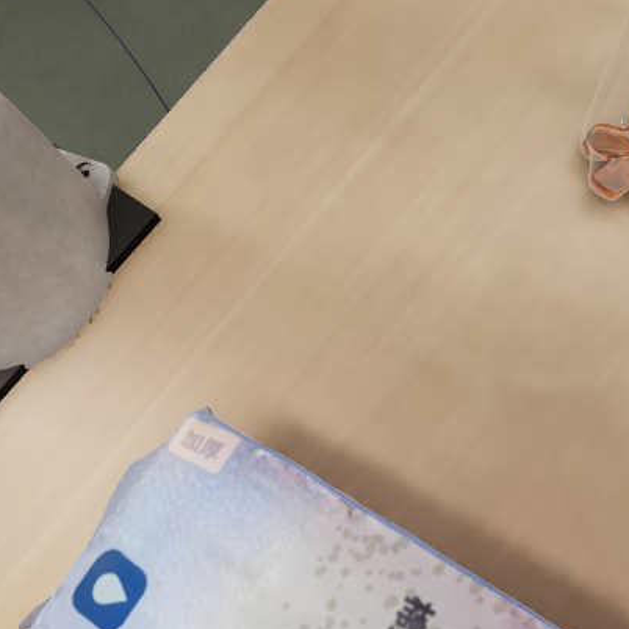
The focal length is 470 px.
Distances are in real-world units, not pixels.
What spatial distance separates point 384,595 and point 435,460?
90 millimetres

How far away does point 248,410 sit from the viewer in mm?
244

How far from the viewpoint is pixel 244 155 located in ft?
1.082

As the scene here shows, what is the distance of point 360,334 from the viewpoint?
0.819 ft

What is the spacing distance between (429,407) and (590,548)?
0.090 meters

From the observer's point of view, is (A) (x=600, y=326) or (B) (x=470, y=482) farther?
(A) (x=600, y=326)

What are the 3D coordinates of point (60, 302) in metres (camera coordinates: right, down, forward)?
(-0.147, -0.002, 0.282)

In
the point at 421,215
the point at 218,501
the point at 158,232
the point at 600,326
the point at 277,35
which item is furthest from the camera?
the point at 277,35

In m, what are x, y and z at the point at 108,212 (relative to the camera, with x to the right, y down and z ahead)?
(-0.133, -0.059, 0.328)

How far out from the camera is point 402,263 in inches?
10.39

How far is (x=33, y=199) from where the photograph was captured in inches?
10.72

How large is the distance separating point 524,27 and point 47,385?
14.08 inches

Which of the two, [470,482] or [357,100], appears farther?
[357,100]

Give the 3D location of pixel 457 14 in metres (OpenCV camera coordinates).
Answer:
(0.091, -0.178, 0.340)

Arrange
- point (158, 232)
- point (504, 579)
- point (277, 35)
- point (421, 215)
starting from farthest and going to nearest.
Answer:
point (277, 35) → point (158, 232) → point (421, 215) → point (504, 579)

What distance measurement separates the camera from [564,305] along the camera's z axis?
23.1 cm

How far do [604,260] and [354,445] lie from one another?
0.152 metres

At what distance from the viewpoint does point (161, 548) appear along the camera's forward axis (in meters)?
0.151

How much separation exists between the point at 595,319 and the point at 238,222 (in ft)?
0.669

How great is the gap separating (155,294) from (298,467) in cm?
17.6

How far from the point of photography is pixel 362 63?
0.342 meters

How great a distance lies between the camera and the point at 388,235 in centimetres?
27.5

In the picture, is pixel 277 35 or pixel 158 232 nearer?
pixel 158 232
